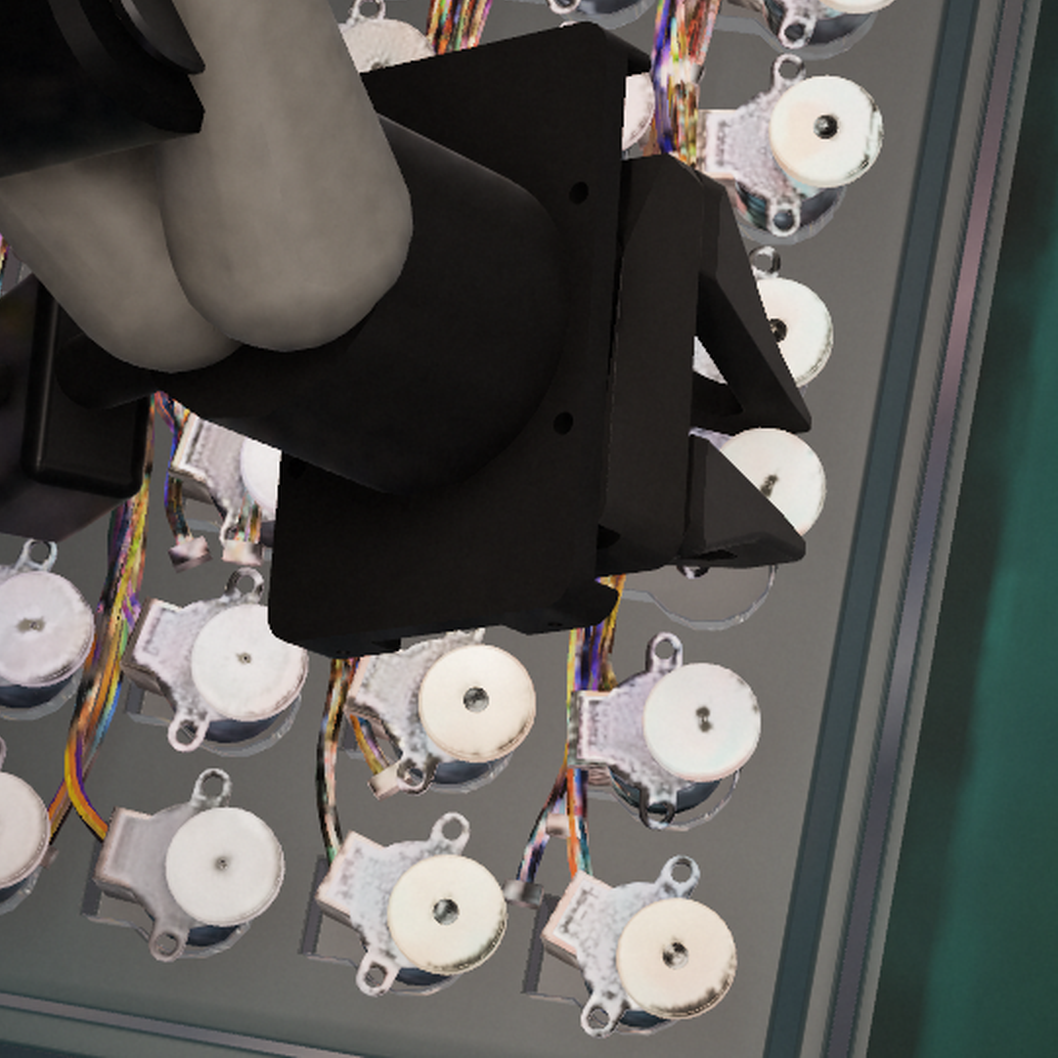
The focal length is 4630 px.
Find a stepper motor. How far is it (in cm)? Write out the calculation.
Pixel: (622, 742)
Edge pixels: (618, 684), (716, 787)
Apparent size = √((716 − 618)² + (787 − 684)²) = 142 px
Actual size ≈ 2.8 cm
Depth = focal length × actual size ÷ apparent size = 4630 × 2.8 ÷ 142 = 91.3 cm
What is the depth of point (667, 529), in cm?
76.4
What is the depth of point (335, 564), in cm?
77.8
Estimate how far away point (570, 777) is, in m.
0.872
